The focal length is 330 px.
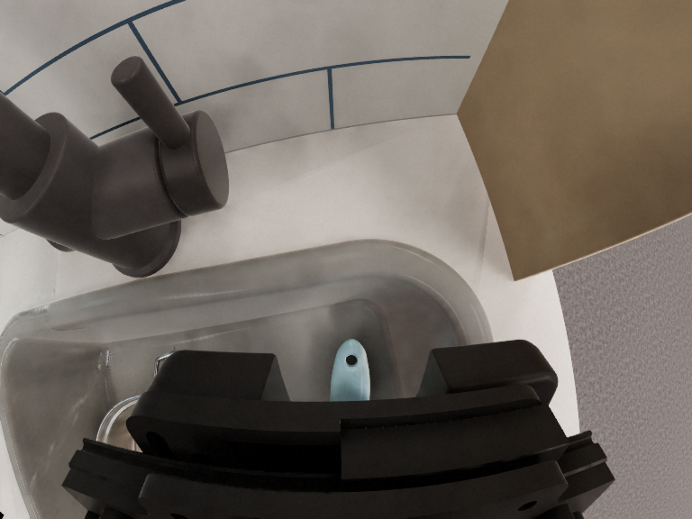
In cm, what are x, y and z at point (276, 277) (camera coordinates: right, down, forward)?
(-2.3, 0.6, 11.0)

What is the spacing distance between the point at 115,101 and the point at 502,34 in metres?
0.124

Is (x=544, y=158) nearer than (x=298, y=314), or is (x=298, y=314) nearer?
(x=544, y=158)

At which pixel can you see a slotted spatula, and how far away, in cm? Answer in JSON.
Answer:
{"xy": [345, 387], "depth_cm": 14.6}

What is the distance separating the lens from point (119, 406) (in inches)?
5.29

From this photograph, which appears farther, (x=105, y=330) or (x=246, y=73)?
(x=105, y=330)

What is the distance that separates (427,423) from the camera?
0.126ft

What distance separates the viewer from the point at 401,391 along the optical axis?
0.538 feet

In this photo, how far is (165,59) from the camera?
7.2cm

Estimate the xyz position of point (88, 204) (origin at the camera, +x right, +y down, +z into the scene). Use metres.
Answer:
(-0.068, -0.014, 0.069)

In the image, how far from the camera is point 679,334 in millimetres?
720

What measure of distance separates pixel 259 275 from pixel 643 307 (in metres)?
1.161

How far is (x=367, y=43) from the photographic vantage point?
8.6 cm

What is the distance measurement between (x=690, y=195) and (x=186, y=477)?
0.095 metres

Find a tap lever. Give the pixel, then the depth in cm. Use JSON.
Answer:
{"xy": [194, 132], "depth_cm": 7.1}

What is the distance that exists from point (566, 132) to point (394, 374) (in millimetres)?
140

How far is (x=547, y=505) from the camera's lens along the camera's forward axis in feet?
0.092

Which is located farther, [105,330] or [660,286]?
[660,286]

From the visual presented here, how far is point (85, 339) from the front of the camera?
0.457 feet
